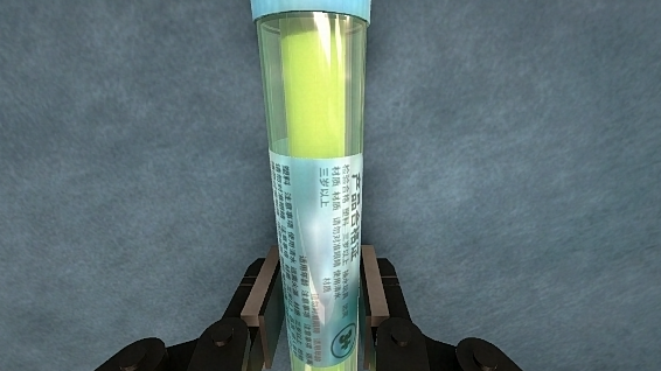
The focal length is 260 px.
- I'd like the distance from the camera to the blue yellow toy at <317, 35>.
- 5.7 centimetres
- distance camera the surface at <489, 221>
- 10.9 centimetres
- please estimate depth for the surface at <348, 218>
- 7.7 centimetres
